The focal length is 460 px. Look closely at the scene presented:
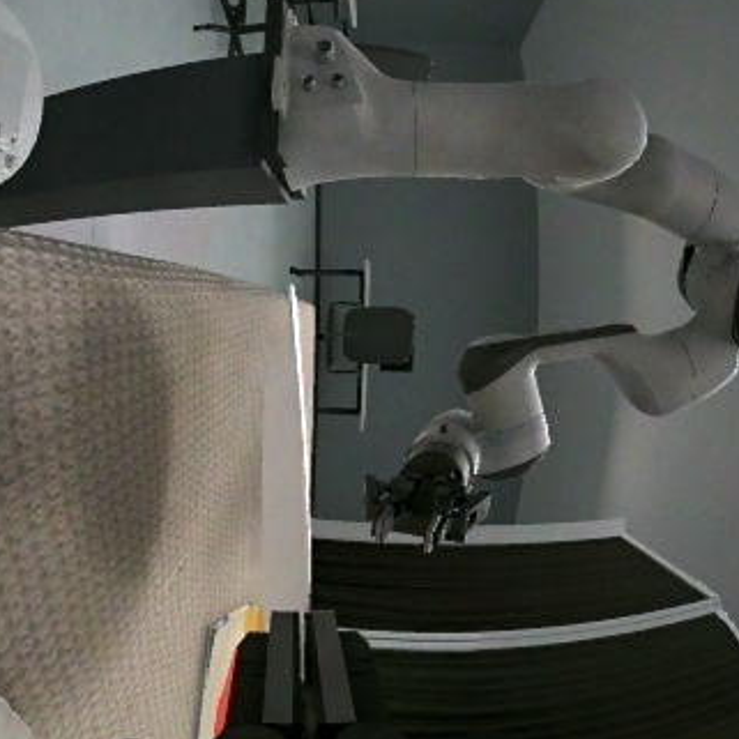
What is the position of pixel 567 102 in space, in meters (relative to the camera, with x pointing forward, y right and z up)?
(0.361, 0.202, 0.245)

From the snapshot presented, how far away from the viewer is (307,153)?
0.430 meters

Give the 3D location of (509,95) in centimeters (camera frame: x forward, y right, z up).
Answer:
(40.2, 15.8, 27.5)

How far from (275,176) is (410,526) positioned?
0.431 metres

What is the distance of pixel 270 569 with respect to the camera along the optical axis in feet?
0.394

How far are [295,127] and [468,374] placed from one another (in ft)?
1.149

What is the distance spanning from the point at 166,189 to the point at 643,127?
20.52 inches

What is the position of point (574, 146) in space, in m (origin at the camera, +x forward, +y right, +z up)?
(0.377, 0.206, 0.206)

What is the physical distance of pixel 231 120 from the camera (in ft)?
1.323

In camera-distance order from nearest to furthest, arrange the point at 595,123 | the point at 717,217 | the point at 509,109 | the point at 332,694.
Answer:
the point at 332,694
the point at 595,123
the point at 509,109
the point at 717,217

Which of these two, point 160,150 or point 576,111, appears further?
point 160,150

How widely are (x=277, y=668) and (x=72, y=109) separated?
59.7 cm

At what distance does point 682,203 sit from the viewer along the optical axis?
17.17 inches

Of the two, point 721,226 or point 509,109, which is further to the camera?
point 721,226

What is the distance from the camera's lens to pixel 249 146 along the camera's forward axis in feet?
1.331

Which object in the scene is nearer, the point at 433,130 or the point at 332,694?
the point at 332,694

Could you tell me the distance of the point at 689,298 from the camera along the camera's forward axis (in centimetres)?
57.5

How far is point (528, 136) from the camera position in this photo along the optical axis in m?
0.403

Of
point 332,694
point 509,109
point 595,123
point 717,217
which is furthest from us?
point 717,217

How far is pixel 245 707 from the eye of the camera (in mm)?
67

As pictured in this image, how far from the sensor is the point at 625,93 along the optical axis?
0.342 meters

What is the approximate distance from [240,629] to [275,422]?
342 mm

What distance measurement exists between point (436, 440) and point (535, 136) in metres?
0.346
